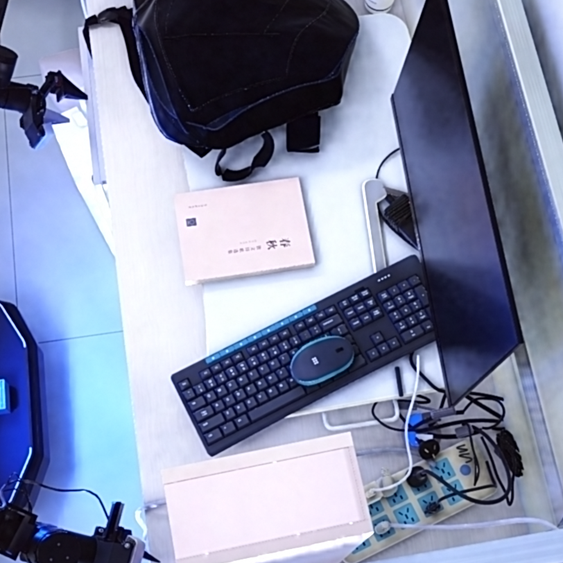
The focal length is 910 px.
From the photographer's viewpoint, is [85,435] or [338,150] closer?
[338,150]

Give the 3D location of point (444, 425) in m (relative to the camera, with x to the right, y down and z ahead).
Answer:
(0.267, 0.235, 1.477)

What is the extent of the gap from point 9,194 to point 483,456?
1.545 metres

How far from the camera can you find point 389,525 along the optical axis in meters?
1.374

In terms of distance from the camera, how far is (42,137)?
5.979 feet

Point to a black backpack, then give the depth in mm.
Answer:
(222, 87), 1519 mm

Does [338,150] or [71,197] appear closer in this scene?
[338,150]

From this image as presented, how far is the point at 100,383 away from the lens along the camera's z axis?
7.515 ft

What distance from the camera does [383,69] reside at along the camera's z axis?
1686mm

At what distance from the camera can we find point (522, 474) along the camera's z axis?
1.439 m

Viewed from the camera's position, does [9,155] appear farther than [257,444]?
Yes

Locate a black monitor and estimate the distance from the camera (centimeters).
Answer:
[486, 322], 117.7 centimeters

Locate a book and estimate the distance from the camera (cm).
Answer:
(217, 231), 154.4 cm

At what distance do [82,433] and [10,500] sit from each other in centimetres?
26.2

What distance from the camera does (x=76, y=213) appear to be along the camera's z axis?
2459 mm

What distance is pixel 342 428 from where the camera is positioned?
146.0 cm

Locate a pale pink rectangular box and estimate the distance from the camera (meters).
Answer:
(248, 533), 0.951 meters

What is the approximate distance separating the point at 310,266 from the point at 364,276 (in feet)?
0.305

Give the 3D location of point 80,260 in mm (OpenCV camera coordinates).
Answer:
(-532, -56, 2410)

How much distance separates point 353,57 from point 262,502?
99.0 centimetres

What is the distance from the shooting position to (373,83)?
65.94 inches
